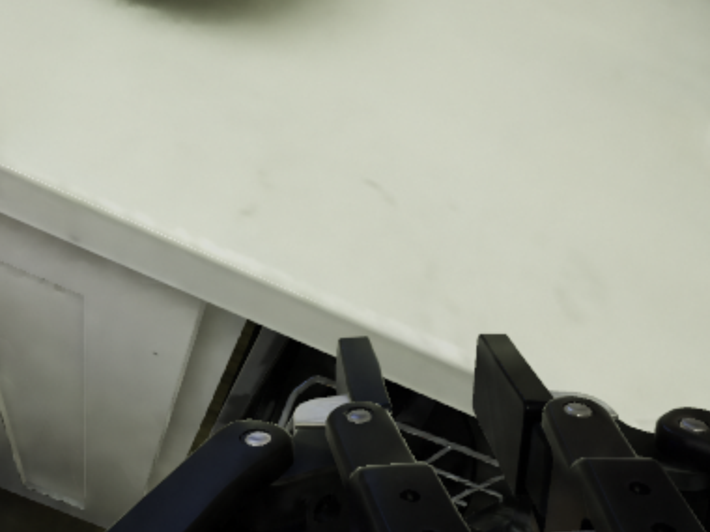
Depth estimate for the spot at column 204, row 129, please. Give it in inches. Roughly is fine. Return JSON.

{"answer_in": 13}

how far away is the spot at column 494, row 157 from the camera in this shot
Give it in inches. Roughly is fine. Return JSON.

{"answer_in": 16}

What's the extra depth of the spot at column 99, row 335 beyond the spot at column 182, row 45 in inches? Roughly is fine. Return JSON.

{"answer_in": 3}

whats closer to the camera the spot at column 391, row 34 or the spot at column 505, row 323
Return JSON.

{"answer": "spot at column 505, row 323"}

